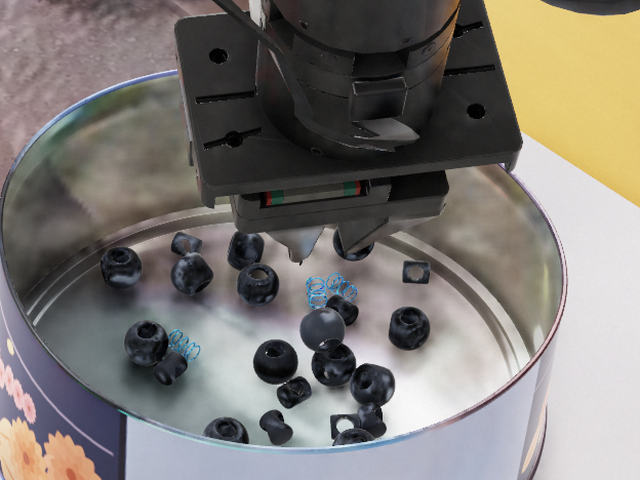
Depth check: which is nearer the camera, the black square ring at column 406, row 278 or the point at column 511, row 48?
the black square ring at column 406, row 278
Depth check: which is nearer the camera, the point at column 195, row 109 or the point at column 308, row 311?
the point at column 195, row 109
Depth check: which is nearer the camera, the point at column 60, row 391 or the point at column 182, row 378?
the point at column 60, row 391
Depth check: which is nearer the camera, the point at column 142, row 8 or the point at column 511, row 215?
the point at column 511, row 215
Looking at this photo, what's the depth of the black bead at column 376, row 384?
around 577 mm
